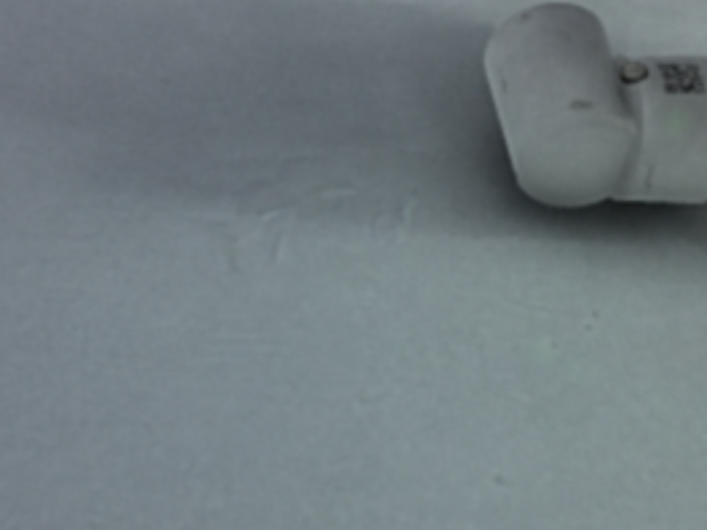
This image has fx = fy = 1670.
lens-to-surface at column 121, row 392 distance: 358 mm
z offset the surface at column 437, row 22 from the surface at column 4, row 199: 102 mm
the pipe fitting @ column 630, row 145 ↔ the surface at column 644, row 293 distance: 38 mm
the pipe fitting @ column 630, row 145 camera range: 421 mm
Euclidean the surface at column 121, row 392–the surface at column 437, row 22: 191 mm
